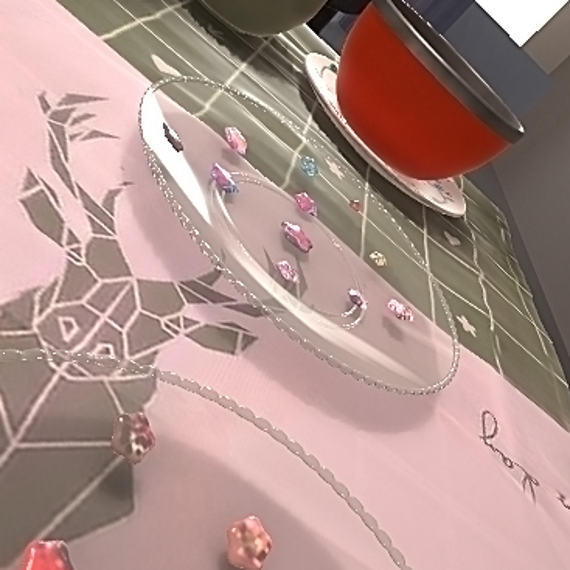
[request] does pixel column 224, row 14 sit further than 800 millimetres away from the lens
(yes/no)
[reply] no
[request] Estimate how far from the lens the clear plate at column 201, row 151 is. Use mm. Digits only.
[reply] 232
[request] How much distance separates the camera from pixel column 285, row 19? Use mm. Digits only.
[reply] 364
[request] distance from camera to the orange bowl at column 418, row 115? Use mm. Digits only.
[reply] 353
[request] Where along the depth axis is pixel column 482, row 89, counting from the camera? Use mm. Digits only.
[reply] 439
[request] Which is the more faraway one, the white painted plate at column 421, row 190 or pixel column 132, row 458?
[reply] white painted plate at column 421, row 190
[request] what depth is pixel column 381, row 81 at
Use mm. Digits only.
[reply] 355
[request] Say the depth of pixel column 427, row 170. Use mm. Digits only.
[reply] 383
